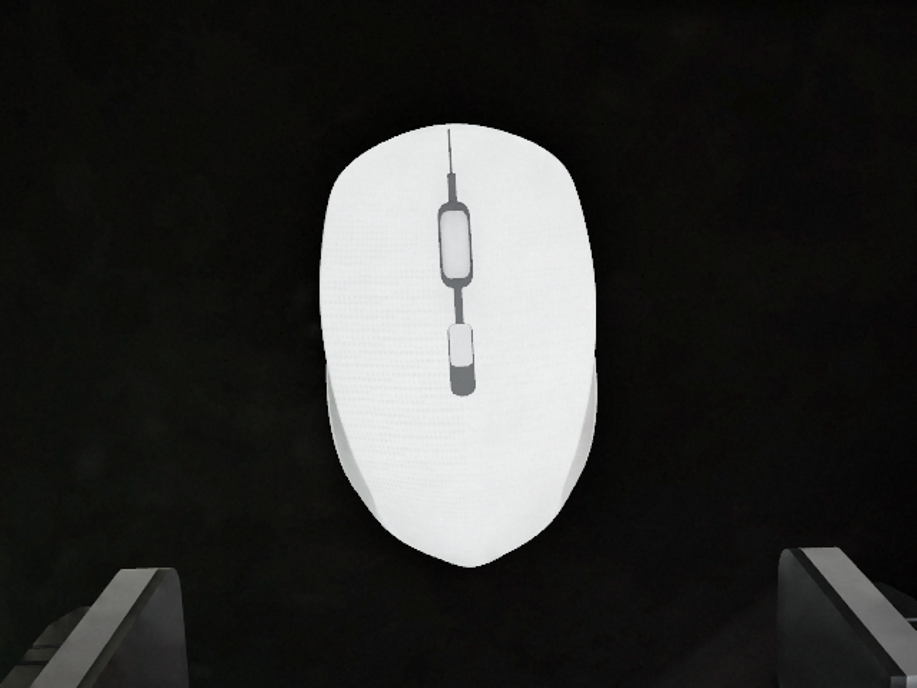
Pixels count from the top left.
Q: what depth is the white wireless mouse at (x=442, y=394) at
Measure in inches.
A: From the viewpoint of this photo, the white wireless mouse at (x=442, y=394) is 8.8 in away.
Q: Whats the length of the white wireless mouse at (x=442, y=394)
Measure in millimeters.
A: The physical length of the white wireless mouse at (x=442, y=394) comes to roughly 97 mm.
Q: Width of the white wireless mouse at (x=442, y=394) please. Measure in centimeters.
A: To fit around the white wireless mouse at (x=442, y=394), the fingers should spread 5.9 cm.
